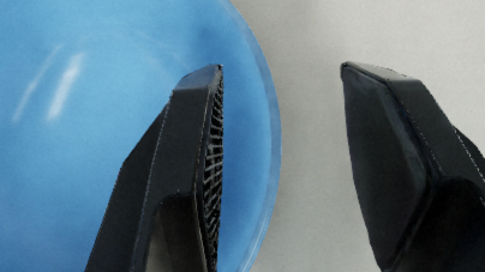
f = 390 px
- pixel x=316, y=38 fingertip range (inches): 2.7
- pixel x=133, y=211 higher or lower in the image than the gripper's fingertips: lower
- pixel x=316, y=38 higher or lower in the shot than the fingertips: higher
